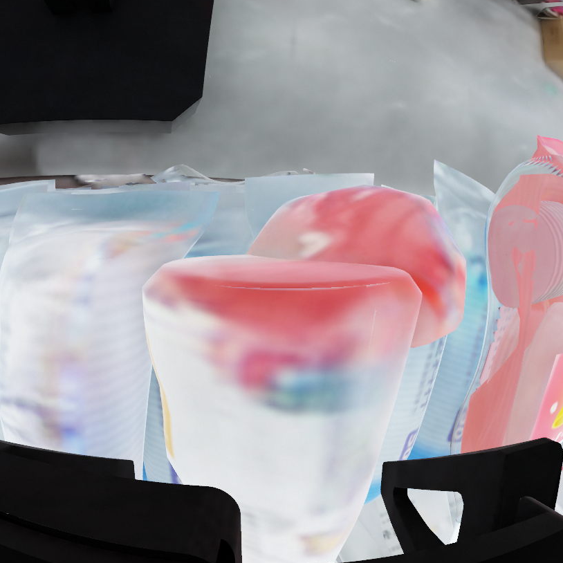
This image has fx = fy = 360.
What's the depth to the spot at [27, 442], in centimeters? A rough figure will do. Approx. 11 cm
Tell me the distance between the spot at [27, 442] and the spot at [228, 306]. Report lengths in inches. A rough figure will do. Approx. 4 in
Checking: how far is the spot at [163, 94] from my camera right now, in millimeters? Approx. 683 mm
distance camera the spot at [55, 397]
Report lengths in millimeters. Approx. 108 mm
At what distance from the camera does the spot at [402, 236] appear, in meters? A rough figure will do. Approx. 0.13 m
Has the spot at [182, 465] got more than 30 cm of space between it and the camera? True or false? False
